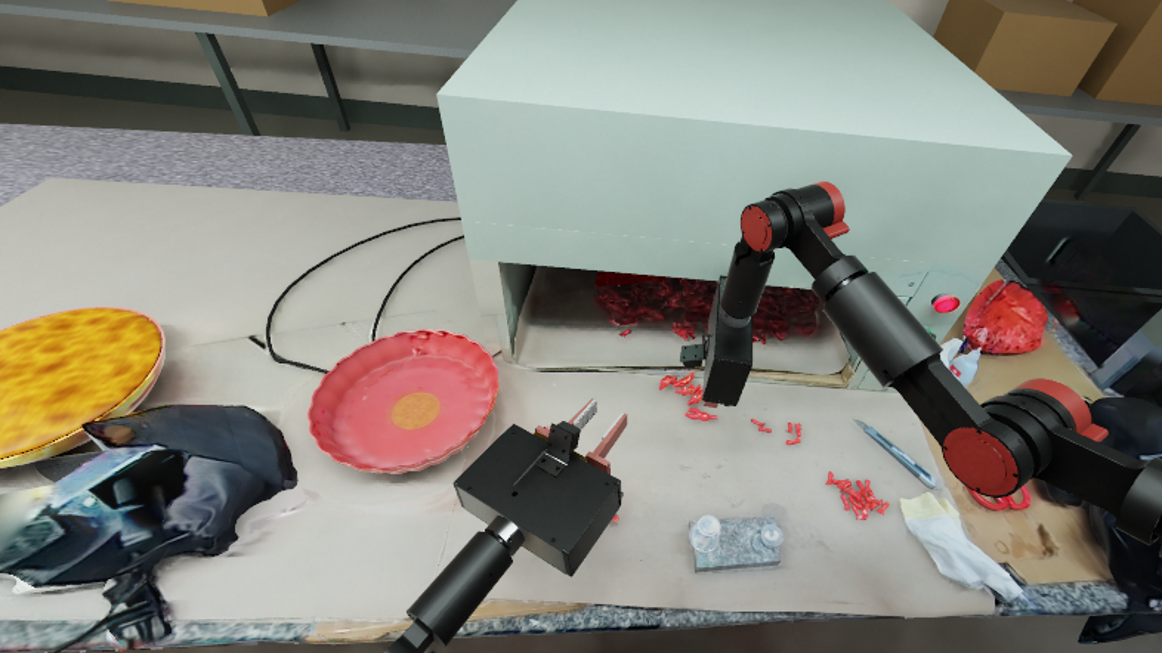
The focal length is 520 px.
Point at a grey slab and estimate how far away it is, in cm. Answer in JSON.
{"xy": [745, 532], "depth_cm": 66.2}
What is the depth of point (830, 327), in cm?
92.3
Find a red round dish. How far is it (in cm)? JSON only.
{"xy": [407, 374], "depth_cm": 81.3}
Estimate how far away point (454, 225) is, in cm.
111.1
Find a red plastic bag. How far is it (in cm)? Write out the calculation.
Location: (1013, 312)
Endpoints: (965, 317), (1048, 317)
Apparent span = 1048 - 965 = 83 px
True span ≈ 16.2 cm
Depth = focal length * true span / apparent span = 520 * 16.2 / 83 = 101.5 cm
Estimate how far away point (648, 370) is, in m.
0.855
